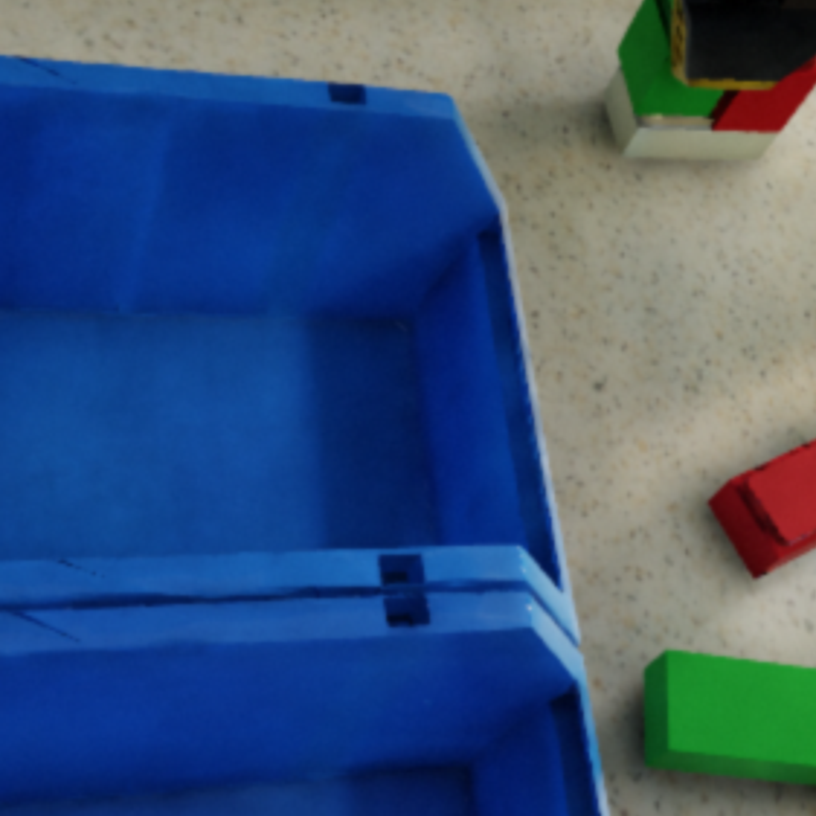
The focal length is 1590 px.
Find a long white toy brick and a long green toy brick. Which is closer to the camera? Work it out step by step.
Long white toy brick: pixel (672, 143), depth: about 63.1 cm
Long green toy brick: pixel (707, 698), depth: about 49.3 cm
Compare the depths: 49.3 < 63.1
Closer: long green toy brick
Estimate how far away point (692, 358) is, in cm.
59.2
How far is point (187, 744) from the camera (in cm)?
41.3
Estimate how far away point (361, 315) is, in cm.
54.3
